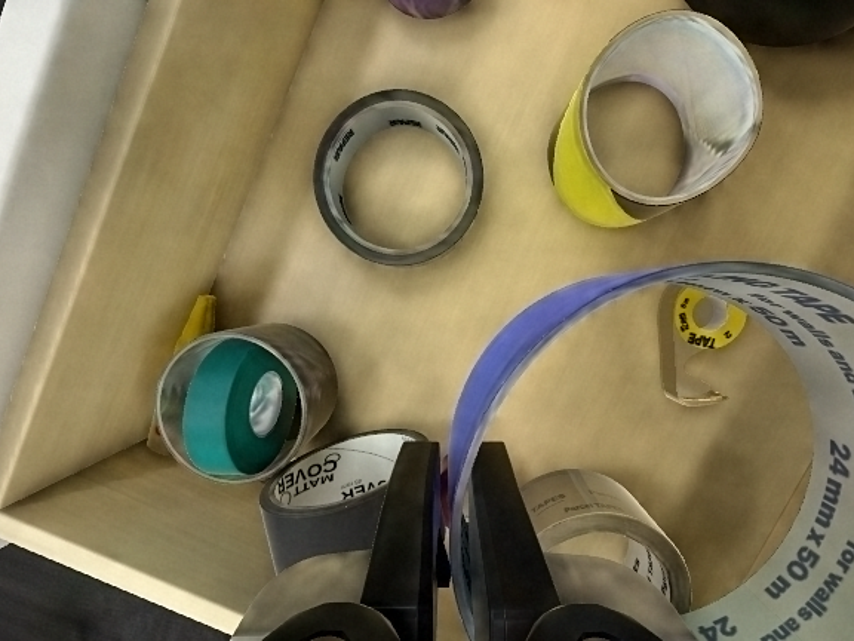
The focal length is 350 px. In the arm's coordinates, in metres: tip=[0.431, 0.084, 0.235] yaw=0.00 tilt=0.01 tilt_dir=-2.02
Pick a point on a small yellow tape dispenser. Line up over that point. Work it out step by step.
Small yellow tape dispenser: pixel (712, 325)
Where the gripper would land: (453, 350)
Error right in the image ≈ 0.161 m
Error up in the image ≈ 0.017 m
Image right, in the arm's axes = (cos(yaw), sin(yaw)) = (cos(0.00), sin(0.00)) = (1.000, 0.000)
Image up, in the arm's axes = (-sin(yaw), cos(yaw)) = (0.000, 1.000)
Move = error right × image right + error up × image up = 0.161 × (1.000, 0.000) + 0.017 × (0.000, 1.000) = (0.161, 0.017) m
New position = tip + move = (0.431, 0.084) + (0.161, 0.017) = (0.592, 0.101) m
Length of the move = √(0.161² + 0.017²) = 0.162 m
Lined up before the move (within 0.02 m)? 0.162 ≥ 0.02, so no
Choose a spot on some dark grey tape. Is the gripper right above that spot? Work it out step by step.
Dark grey tape: pixel (363, 122)
Where the gripper would land: (453, 350)
Error right in the image ≈ -0.050 m
Error up in the image ≈ 0.132 m
Image right, in the arm's axes = (cos(yaw), sin(yaw)) = (cos(0.00), sin(0.00)) = (1.000, 0.000)
Image up, in the arm's axes = (-sin(yaw), cos(yaw)) = (0.000, 1.000)
Move = error right × image right + error up × image up = -0.050 × (1.000, 0.000) + 0.132 × (0.000, 1.000) = (-0.050, 0.132) m
New position = tip + move = (0.431, 0.084) + (-0.050, 0.132) = (0.381, 0.216) m
Length of the move = √((-0.050)² + 0.132²) = 0.141 m
Lined up (within 0.02 m)? 0.141 ≥ 0.02, so no
